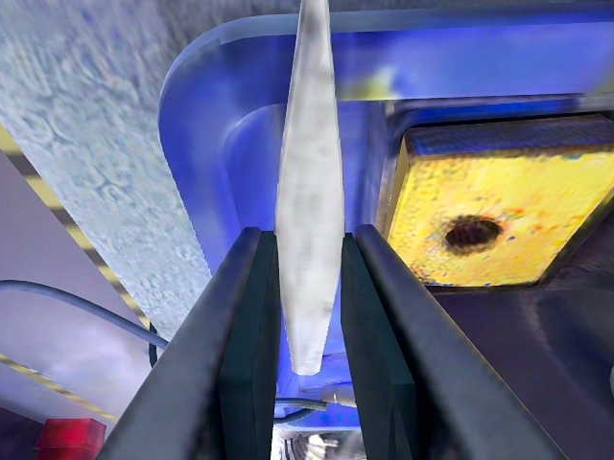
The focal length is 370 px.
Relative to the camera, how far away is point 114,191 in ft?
0.48

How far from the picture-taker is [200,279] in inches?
7.79

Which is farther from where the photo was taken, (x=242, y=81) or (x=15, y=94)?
(x=15, y=94)

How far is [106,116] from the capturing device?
0.390ft

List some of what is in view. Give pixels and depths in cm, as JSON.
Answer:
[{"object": "yellow sponge", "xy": [510, 172], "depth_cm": 10.0}, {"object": "blue-grey cord", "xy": [82, 304], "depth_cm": 22.3}]

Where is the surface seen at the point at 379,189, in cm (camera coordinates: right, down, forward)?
(2.0, -1.1, 10.5)

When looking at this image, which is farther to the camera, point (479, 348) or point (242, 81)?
point (479, 348)

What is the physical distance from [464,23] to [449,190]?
4.5cm

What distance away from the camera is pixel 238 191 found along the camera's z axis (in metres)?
0.10

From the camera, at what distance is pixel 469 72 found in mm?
76

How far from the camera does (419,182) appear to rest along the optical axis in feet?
0.33

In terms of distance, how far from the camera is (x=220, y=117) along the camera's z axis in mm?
82

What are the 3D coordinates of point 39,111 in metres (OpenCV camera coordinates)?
(-0.085, -0.038, 0.117)

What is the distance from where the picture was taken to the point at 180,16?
0.10 metres

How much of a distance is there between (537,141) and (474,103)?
2.5 centimetres

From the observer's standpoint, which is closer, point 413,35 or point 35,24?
point 413,35
